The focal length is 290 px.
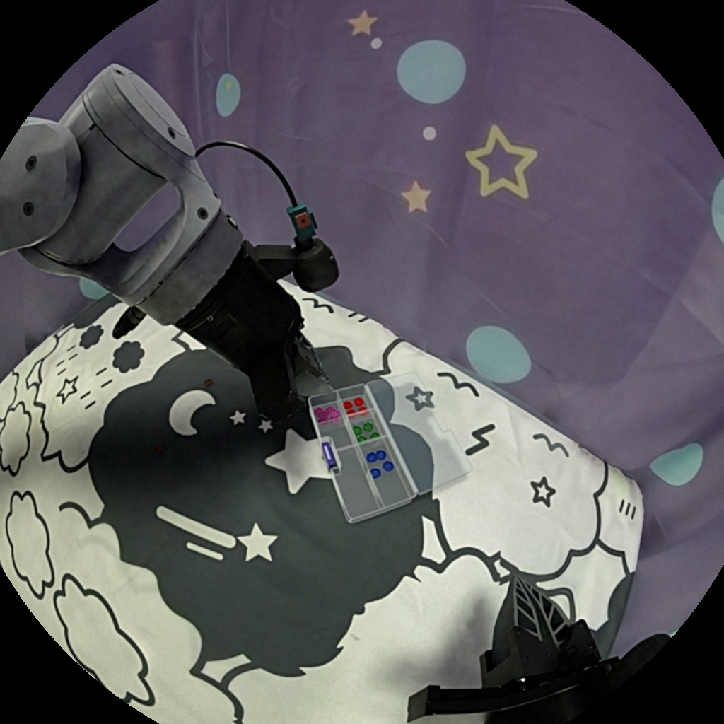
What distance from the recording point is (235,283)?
0.142 metres

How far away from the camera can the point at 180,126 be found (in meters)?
0.088

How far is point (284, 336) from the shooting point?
0.179 metres

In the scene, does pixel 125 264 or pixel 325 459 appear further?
pixel 325 459

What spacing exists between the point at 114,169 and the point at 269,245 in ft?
0.361

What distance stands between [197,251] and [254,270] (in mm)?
42

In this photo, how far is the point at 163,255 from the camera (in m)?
0.102

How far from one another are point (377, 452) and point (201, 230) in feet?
0.783

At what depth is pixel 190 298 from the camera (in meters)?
0.124

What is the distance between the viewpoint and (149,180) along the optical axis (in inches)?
3.36

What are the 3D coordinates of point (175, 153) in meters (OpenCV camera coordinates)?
(-0.081, -0.091, 0.082)

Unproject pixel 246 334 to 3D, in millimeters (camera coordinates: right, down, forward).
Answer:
(-68, -17, 160)

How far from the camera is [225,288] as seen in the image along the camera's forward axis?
0.138 metres

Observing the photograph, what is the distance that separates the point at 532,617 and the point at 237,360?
24.3 centimetres

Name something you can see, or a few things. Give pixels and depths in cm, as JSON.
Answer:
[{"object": "clear storage box", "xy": [389, 401], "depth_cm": 29.7}]

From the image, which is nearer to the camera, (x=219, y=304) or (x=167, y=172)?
(x=167, y=172)

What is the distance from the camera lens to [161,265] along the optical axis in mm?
103

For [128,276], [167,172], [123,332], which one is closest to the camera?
[167,172]
